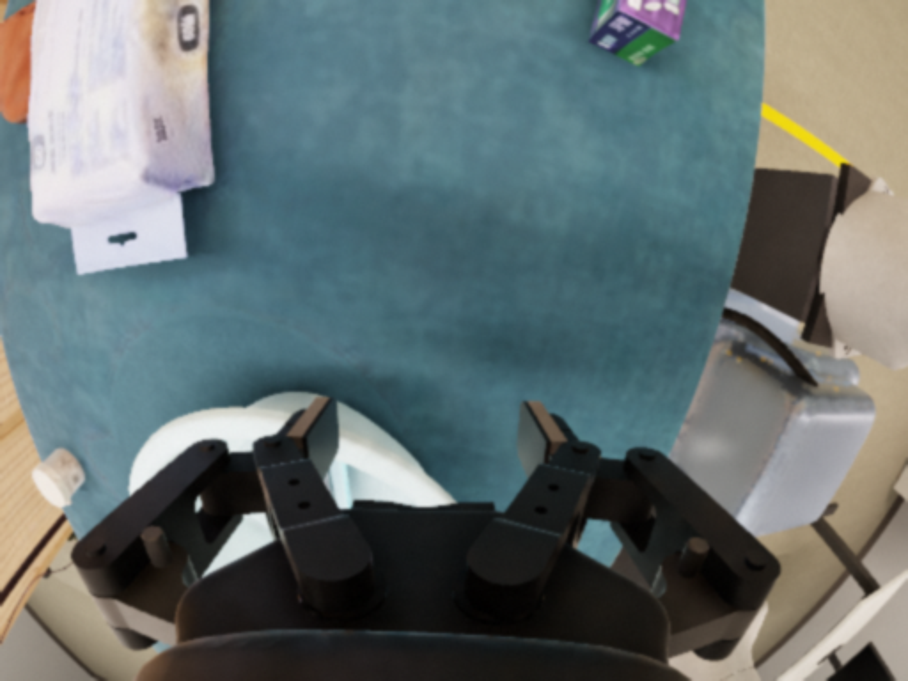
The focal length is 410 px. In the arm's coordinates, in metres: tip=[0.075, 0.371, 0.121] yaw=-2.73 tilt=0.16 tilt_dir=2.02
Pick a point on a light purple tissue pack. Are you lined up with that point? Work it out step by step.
Light purple tissue pack: pixel (110, 57)
Spot straight below the gripper: (431, 317)
Offset right in the picture ≈ -0.177 m
Offset up in the picture ≈ 0.172 m
Picture right, in the arm's axes = (cos(yaw), sin(yaw)) = (cos(-2.73), sin(-2.73)) = (-0.916, -0.400)
Picture up, in the arm's axes = (-sin(yaw), cos(yaw)) = (0.400, -0.916)
Move = offset right × picture right + offset up × picture up = -0.177 × (-0.916, -0.400) + 0.172 × (0.400, -0.916) = (0.231, -0.087) m
New position = tip + move = (0.075, 0.371) + (0.231, -0.087) = (0.306, 0.284) m
Distance to move = √(0.231² + (-0.087)²) = 0.247 m
Lined up (within 0.02 m)? 0.247 ≥ 0.02, so no
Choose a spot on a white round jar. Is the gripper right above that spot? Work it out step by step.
White round jar: pixel (62, 463)
Spot straight below the gripper: (431, 317)
Offset right in the picture ≈ -0.400 m
Offset up in the picture ≈ -0.157 m
Picture right, in the arm's axes = (cos(yaw), sin(yaw)) = (cos(-2.73), sin(-2.73)) = (-0.916, -0.400)
Picture up, in the arm's axes = (-sin(yaw), cos(yaw)) = (0.400, -0.916)
Move = offset right × picture right + offset up × picture up = -0.400 × (-0.916, -0.400) + (-0.157) × (0.400, -0.916) = (0.304, 0.304) m
New position = tip + move = (0.075, 0.371) + (0.304, 0.304) = (0.379, 0.675) m
Distance to move = √(0.304² + 0.304²) = 0.430 m
Lined up (within 0.02 m)? 0.430 ≥ 0.02, so no
